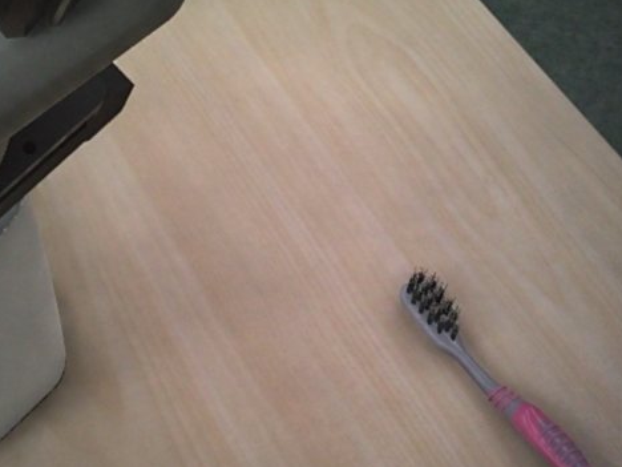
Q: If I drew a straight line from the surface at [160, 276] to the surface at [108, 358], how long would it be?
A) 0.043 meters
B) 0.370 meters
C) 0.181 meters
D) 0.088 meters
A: A
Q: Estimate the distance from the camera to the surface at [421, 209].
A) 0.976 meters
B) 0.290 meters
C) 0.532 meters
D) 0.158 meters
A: C
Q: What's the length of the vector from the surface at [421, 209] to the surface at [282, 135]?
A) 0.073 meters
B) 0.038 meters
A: A
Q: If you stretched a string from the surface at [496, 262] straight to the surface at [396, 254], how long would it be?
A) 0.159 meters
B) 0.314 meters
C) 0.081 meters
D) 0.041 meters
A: D
